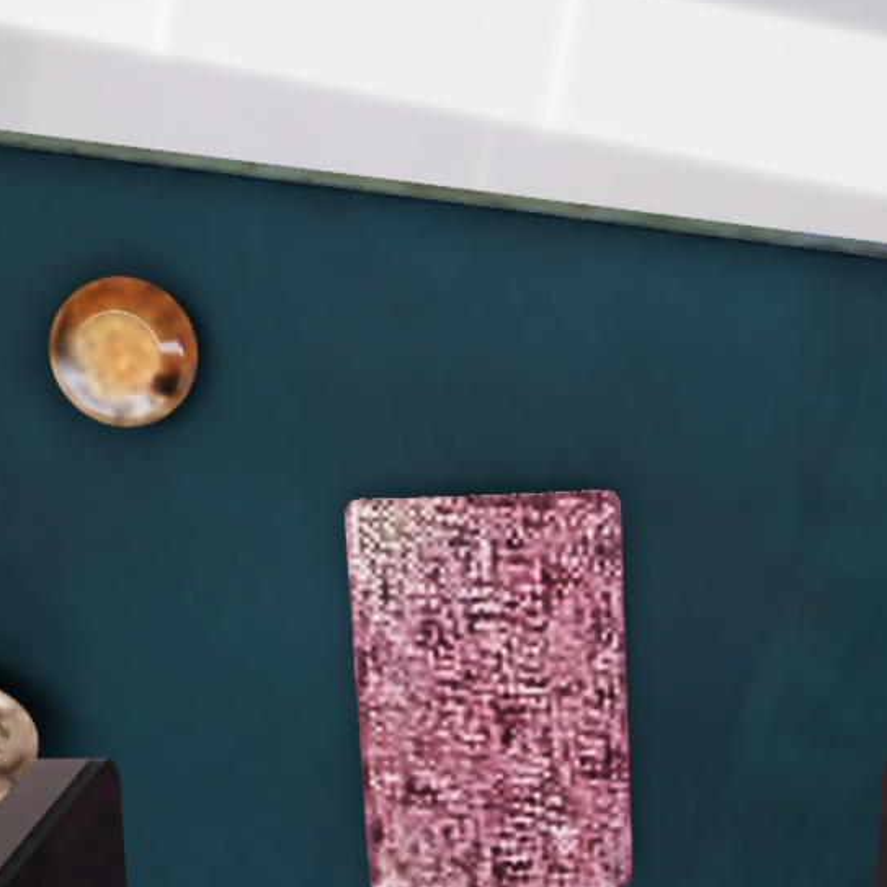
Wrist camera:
- Does the TCP fall short of the playing card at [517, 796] after 3 inches along its heading?
A: No
B: Yes
- B
- how much to move the arm left or right and up or down so it lines up with the glossy amber-brown disc
A: left: 3.0 inches, up: 1.6 inches
B: left: 3.0 inches, down: 1.6 inches
C: right: 3.0 inches, down: 1.6 inches
D: right: 3.0 inches, up: 1.6 inches
- A
- Should the TCP slide left or right to align with the point at [392, 518]?
A: right
B: left
- B
- Along the approach direction, how far must the gripper still advance to reach the glossy amber-brown disc?
A: 11.0 inches
B: 6.0 inches
C: 3.2 inches
- B
- What is the fingertip distance to the point at [634, 289]?
A: 6.6 inches
B: 1.5 inches
C: 0.8 inches
D: 3.2 inches
- A
- Depth to the point at [392, 518], please.
A: 17.9 inches
B: 11.8 inches
C: 5.2 inches
D: 7.8 inches
- B
